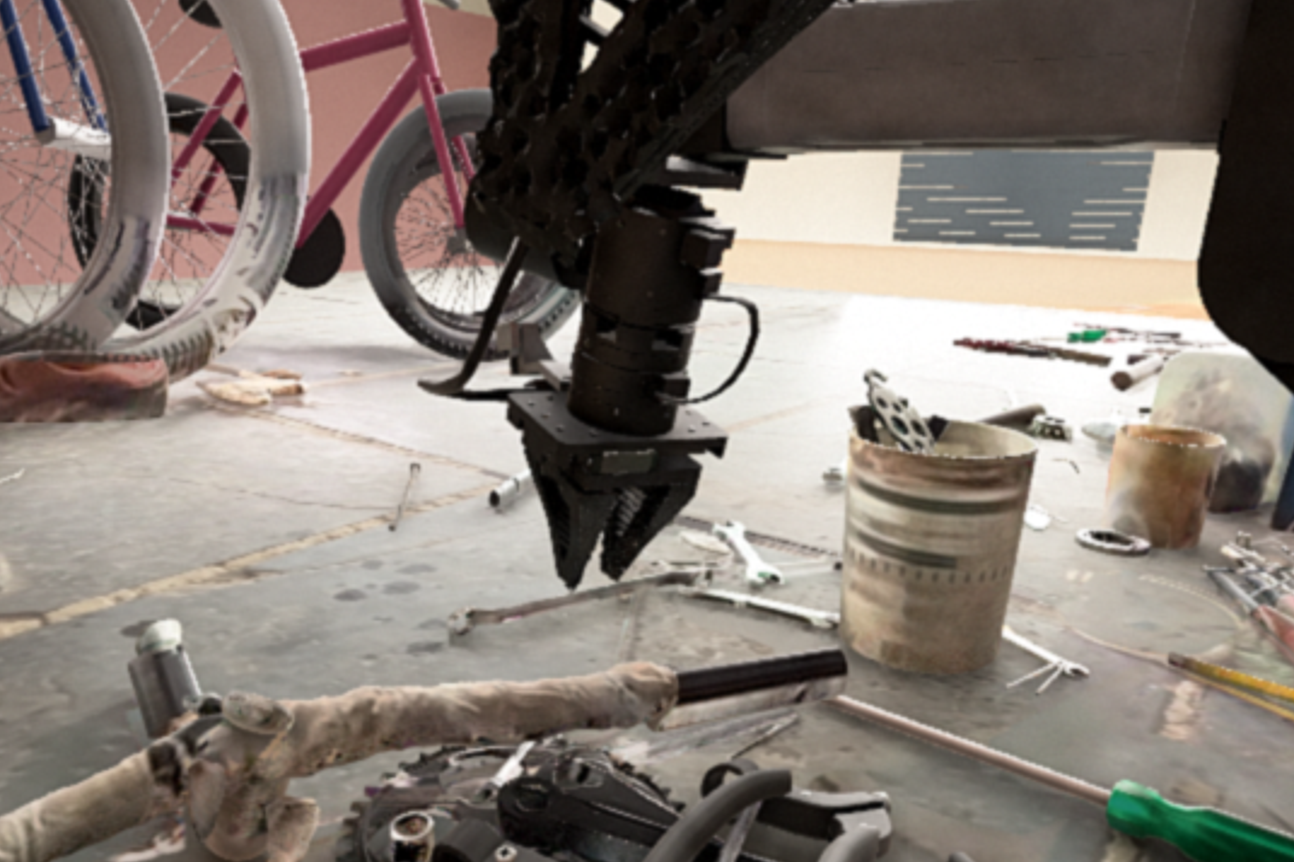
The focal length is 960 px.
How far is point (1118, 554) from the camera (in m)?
0.87
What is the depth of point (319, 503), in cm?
97.1
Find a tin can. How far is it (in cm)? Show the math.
Location: (969, 525)
Edge pixels: (843, 541), (1018, 550)
Size in the image = sqrt((1018 - 843)^2 + (550 - 541)^2) = 175 px
Physical size: about 11.2 cm
Distance = focal length * physical size / size in the image = 960 * 11.2 / 175 = 61.4 cm
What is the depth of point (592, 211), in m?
0.12
